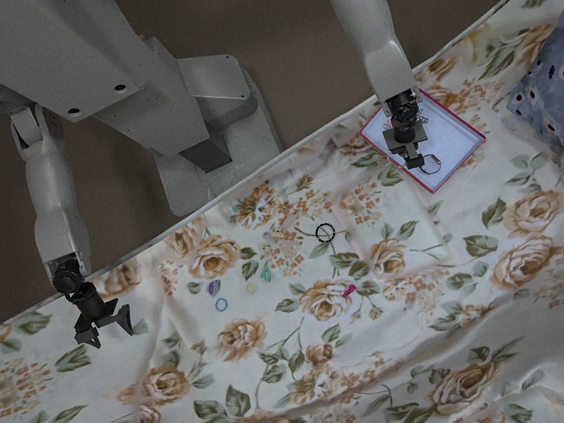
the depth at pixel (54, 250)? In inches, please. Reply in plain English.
Relative to the camera, pixel (54, 250) sits at a depth of 40.3 in.
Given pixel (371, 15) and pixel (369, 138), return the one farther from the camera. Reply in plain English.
Between pixel (371, 15) and pixel (369, 138), the object deeper in the scene is pixel (369, 138).
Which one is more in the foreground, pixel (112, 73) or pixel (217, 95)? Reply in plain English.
Of pixel (112, 73) and pixel (217, 95), nearest the camera position is pixel (112, 73).
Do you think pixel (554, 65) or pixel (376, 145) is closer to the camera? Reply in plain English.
In this photo, of pixel (554, 65) and pixel (376, 145), the one closer to the camera is pixel (554, 65).
